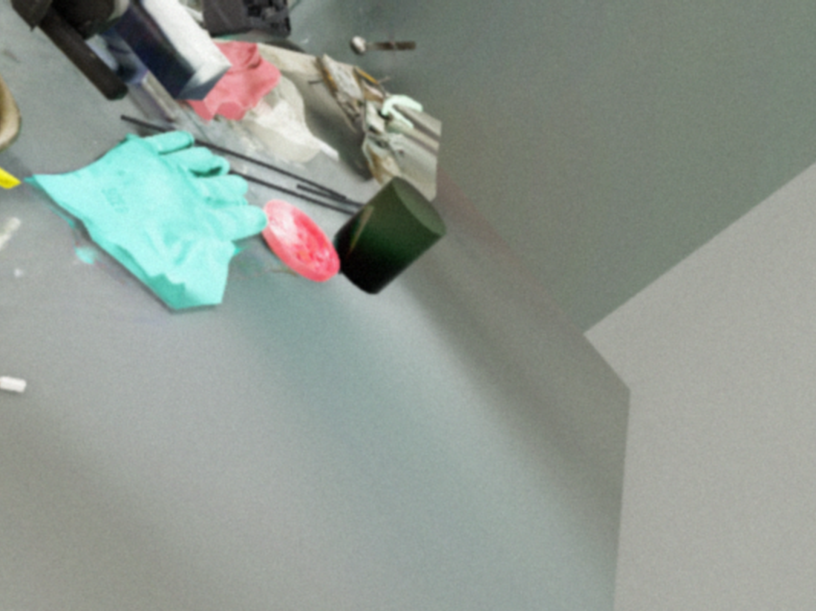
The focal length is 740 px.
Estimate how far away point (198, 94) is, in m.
0.761
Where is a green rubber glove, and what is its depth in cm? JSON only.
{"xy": [190, 199], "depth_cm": 67.8}
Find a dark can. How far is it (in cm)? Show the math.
Position in the image: (374, 261)
Endpoints: (343, 274), (427, 199)
Apparent span = sqrt((427 - 343)**2 + (274 - 199)**2) = 113 px
Real span ~ 13.7 cm
Distance = focal length * real span / apparent span = 740 * 13.7 / 113 = 89.7 cm
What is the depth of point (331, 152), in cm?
108.6
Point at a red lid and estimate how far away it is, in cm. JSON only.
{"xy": [311, 259], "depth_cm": 81.9}
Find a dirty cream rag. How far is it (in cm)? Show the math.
Position in the image: (287, 112)
Endpoints: (261, 98), (318, 153)
Apparent span = sqrt((318 - 261)**2 + (153 - 98)**2) = 79 px
Real span ~ 10.5 cm
Distance = focal length * real span / apparent span = 740 * 10.5 / 79 = 98.4 cm
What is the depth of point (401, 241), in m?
0.834
